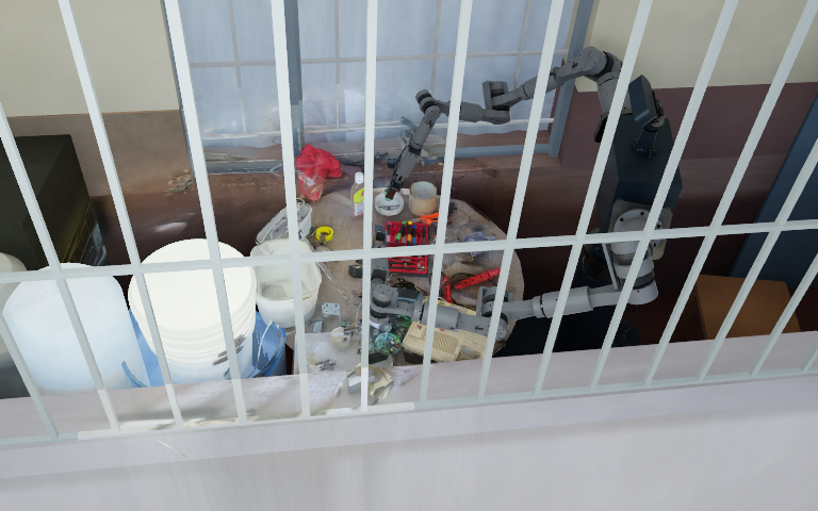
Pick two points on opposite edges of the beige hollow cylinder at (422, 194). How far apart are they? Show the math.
Physical size ≈ 11.2 cm
Edge pixels: (421, 214), (423, 181)
Size in pixels = √((423 − 421)² + (214 − 181)²) = 33 px
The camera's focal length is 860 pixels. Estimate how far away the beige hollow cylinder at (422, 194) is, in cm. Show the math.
Distance = focal length × physical size / size in pixels = 860 × 11.2 / 33 = 291.9 cm
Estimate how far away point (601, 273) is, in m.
2.492
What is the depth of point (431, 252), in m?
1.704
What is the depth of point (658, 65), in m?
2.697
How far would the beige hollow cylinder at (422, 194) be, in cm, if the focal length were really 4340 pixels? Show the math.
Distance = focal length × physical size / size in pixels = 4340 × 11.2 / 33 = 1473.0 cm
